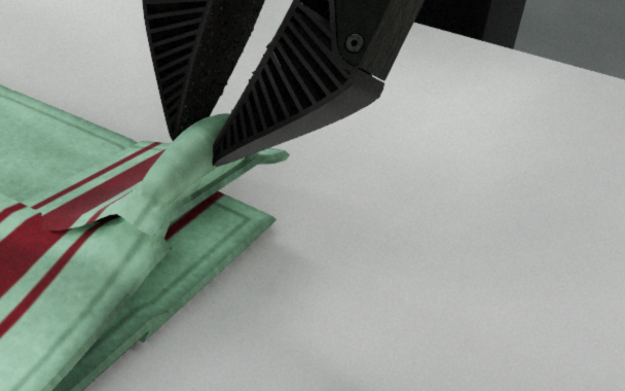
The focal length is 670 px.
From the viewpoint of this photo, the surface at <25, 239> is 21.2 cm away.
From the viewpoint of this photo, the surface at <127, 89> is 33.4 cm away.
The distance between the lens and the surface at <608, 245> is 26.4 cm.
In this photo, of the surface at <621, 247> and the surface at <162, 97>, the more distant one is the surface at <621, 247>.
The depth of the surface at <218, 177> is 20.7 cm.
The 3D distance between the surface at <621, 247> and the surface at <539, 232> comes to 3.0 cm.
